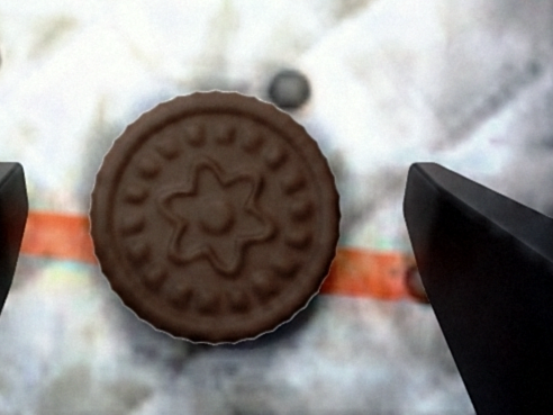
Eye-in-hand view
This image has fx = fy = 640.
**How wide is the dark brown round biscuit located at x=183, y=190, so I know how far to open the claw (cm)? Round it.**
5cm

